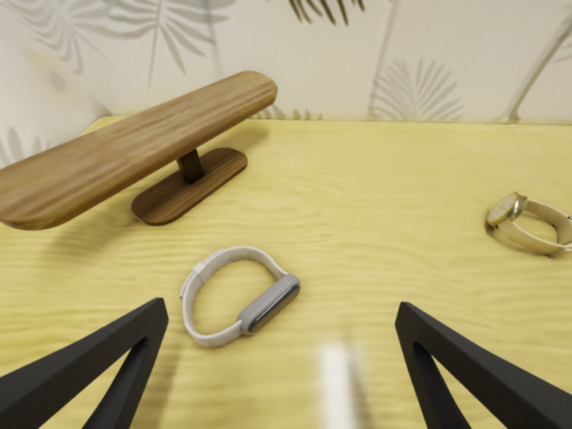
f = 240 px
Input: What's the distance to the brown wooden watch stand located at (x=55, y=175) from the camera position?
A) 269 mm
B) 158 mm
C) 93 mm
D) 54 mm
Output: B)
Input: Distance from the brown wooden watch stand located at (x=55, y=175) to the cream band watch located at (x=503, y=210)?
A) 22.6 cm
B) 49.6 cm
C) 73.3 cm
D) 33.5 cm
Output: D)
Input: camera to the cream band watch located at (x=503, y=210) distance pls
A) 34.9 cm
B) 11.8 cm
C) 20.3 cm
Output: C)
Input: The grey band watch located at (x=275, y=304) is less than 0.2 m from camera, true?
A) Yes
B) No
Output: A)
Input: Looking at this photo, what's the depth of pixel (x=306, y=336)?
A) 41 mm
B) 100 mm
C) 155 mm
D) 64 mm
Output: C)
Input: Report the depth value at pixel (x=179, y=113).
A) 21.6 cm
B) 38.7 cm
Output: A)
